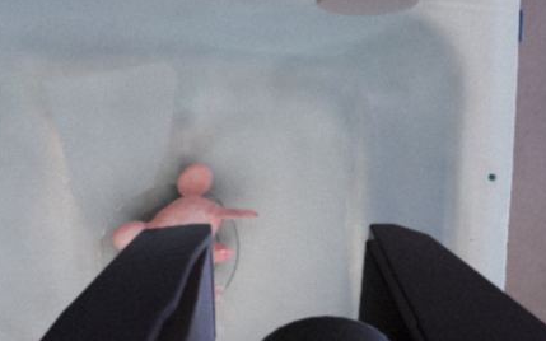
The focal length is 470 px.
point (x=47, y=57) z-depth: 16.7 cm
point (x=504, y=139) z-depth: 18.8 cm
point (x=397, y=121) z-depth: 20.9 cm
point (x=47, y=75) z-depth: 17.1 cm
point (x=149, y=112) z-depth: 18.8 cm
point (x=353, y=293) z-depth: 23.5 cm
